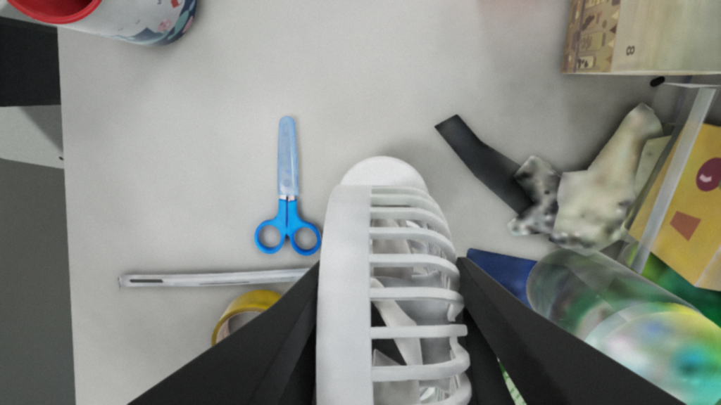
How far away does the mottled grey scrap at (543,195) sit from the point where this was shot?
311 mm

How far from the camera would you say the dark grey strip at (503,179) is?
316 mm

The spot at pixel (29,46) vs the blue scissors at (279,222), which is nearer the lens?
The blue scissors at (279,222)

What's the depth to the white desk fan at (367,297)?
89 mm

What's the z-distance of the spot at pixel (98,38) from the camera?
305 mm

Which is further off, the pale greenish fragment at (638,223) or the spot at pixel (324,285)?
The pale greenish fragment at (638,223)

